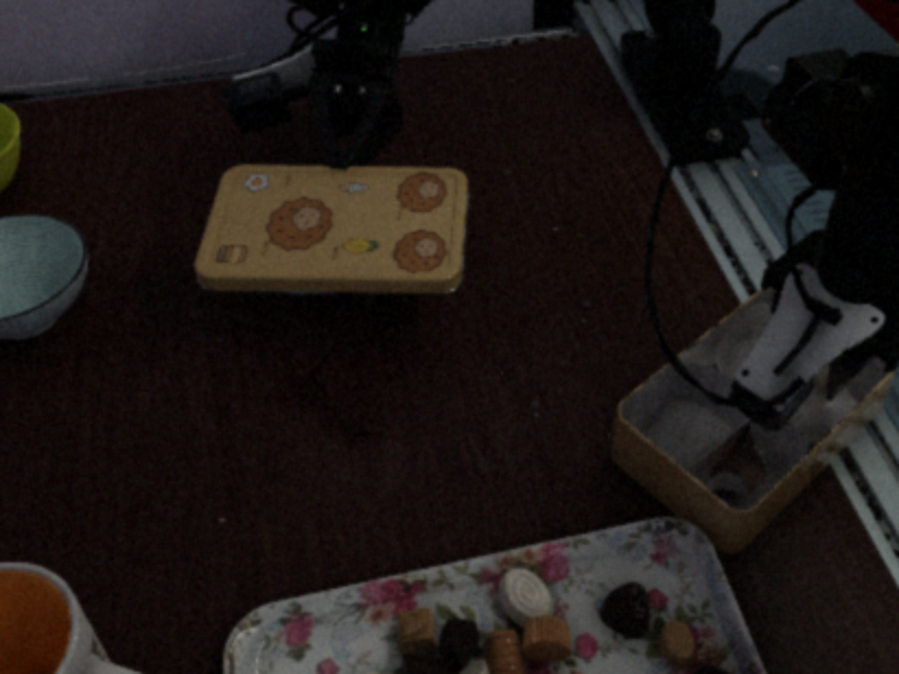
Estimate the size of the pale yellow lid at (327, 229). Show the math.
Physical size ≈ 19.3 cm
Opposite edges: (206, 228), (465, 232)
Apparent size = √((465 - 206)² + (232 - 228)²) = 259 px
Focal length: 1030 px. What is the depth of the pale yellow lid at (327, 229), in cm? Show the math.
Distance = focal length × physical size / apparent size = 1030 × 19.3 / 259 = 76.8 cm
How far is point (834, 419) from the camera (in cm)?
75.1
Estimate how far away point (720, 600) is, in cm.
64.0
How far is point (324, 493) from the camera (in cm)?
69.7
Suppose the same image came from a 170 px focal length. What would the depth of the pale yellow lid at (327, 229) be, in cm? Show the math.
Distance = focal length × physical size / apparent size = 170 × 19.3 / 259 = 12.7 cm
